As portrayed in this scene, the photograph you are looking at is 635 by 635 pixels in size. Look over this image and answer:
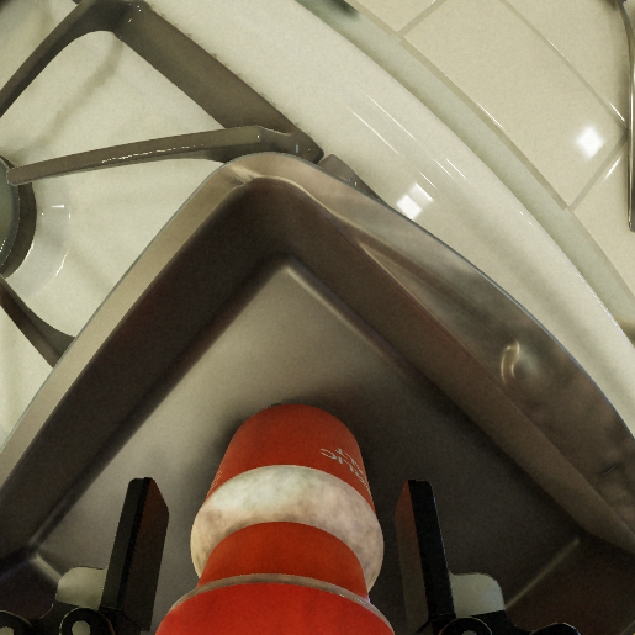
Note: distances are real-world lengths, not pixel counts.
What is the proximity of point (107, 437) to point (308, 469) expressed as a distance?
88mm

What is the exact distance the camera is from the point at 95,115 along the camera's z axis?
196mm

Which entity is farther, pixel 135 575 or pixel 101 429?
pixel 101 429

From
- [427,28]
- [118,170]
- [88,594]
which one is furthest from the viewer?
[118,170]

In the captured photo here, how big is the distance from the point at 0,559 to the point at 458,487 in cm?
19.3

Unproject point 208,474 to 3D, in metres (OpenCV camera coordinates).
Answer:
(-0.039, 0.057, 0.155)

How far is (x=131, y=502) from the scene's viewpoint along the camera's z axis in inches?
3.91

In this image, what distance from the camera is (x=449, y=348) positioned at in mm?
111

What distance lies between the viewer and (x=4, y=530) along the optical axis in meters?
0.12

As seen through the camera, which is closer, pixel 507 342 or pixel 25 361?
pixel 507 342

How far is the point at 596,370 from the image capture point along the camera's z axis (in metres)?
0.18

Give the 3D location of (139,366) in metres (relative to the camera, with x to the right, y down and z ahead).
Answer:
(-0.053, 0.015, 0.127)

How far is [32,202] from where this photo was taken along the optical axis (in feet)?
0.61

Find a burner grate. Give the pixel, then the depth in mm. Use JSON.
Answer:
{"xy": [185, 69], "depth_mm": 163}

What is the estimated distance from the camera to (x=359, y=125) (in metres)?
0.17

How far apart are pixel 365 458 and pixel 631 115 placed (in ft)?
0.64

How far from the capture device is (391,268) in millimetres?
103

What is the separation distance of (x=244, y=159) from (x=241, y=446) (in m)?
0.08
